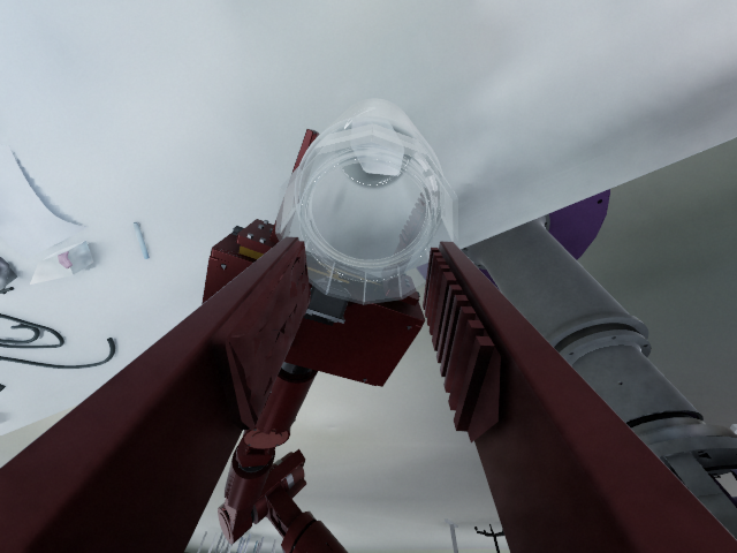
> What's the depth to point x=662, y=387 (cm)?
about 34 centimetres
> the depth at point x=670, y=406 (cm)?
about 32 centimetres
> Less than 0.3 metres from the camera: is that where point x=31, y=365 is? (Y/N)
N
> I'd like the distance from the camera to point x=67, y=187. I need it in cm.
about 27 centimetres
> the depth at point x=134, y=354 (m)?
about 0.46 metres
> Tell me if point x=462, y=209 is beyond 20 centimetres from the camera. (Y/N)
Y
